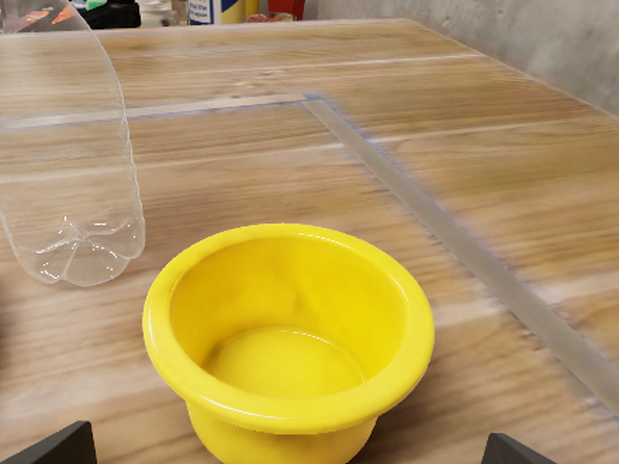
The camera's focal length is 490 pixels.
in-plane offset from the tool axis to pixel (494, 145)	Right by 146 mm, up by 30 mm.
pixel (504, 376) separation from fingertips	116 mm.
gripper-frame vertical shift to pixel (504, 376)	Down by 28 mm.
